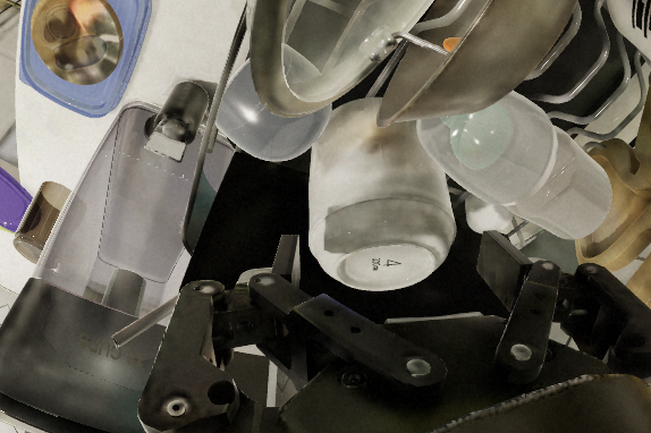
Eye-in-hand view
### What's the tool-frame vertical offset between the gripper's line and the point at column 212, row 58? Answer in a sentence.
It's 0.100 meters up.

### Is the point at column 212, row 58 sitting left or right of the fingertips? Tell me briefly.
Should be left.

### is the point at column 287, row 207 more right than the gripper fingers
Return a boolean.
false

